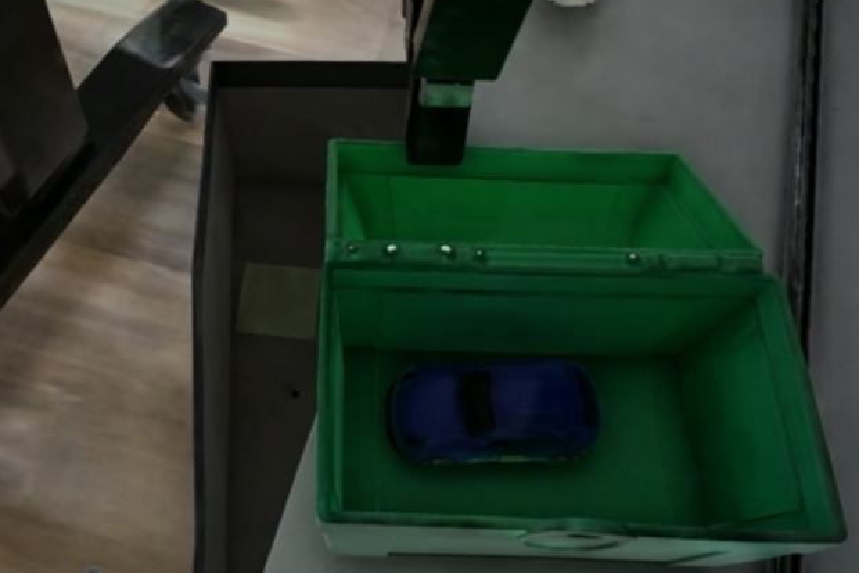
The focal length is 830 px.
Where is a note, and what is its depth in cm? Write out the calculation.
Pixel: (284, 305)
Opposite edges: (239, 297), (317, 304)
Size in pixels = sqrt((317 - 239)^2 + (304 - 297)^2) = 78 px
True size ≈ 4.9 cm
Distance from the camera = focal length * true size / size in pixels = 830 * 4.9 / 78 = 52.1 cm
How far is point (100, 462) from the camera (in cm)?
88.1
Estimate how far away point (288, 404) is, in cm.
49.8
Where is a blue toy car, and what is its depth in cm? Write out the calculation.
Pixel: (507, 401)
Opposite edges: (385, 415), (599, 408)
Size in pixels = sqrt((599 - 385)^2 + (415 - 408)^2) = 214 px
True size ≈ 7.0 cm
Distance from the camera = focal length * true size / size in pixels = 830 * 7.0 / 214 = 27.1 cm
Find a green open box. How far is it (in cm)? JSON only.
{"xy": [543, 221], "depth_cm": 32.6}
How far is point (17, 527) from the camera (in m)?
0.847
